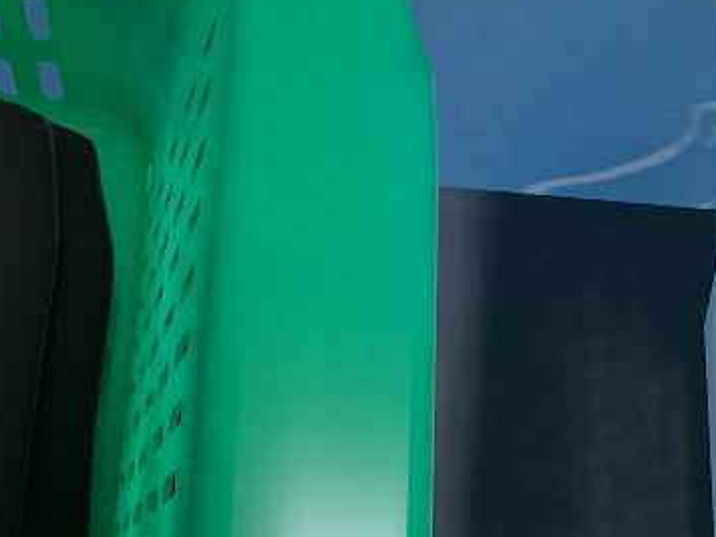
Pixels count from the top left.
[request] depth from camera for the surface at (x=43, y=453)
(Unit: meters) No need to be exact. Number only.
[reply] 0.16
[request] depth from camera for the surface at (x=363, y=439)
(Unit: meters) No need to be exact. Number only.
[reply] 0.10
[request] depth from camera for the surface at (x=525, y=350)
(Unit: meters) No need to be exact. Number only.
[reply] 0.21
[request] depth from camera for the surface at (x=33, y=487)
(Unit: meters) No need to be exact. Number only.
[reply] 0.16
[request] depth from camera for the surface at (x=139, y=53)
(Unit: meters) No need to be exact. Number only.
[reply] 0.19
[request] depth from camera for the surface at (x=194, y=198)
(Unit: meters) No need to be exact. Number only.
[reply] 0.13
